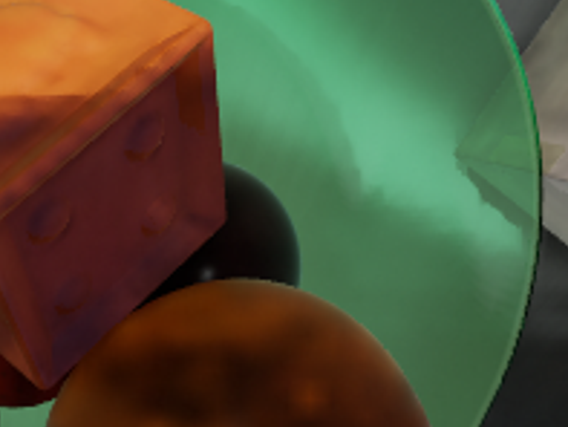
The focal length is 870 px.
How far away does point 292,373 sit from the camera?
136 millimetres

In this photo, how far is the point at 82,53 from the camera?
146 mm

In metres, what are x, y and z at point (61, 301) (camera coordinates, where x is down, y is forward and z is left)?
(0.016, 0.153, 0.040)

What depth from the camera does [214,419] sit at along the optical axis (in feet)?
0.427

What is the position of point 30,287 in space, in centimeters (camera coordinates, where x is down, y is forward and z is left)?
(1.3, 14.4, 4.3)

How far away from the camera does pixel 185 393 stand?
13.3 cm

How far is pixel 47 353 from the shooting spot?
0.156 m

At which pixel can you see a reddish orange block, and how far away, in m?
(76, 171), 0.139 m

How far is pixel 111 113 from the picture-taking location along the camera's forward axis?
5.25 inches

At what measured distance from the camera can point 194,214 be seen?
18.0 cm

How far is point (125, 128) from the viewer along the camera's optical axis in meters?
0.145
